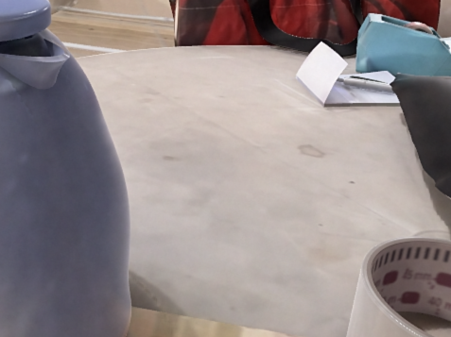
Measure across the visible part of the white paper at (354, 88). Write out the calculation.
True size ≈ 11.1 cm
Edges: (301, 65), (394, 106)
Size in the image = √((394 − 301)² + (106 − 65)²) = 102 px
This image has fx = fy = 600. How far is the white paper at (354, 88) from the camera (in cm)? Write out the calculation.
Distance from the camera = focal length × true size / size in the image = 600 × 11.1 / 102 = 65.3 cm
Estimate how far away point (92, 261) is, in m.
0.25
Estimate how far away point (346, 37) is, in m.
0.86
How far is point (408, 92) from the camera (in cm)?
55.8
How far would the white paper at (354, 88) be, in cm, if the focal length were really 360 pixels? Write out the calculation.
Distance from the camera = focal length × true size / size in the image = 360 × 11.1 / 102 = 39.2 cm
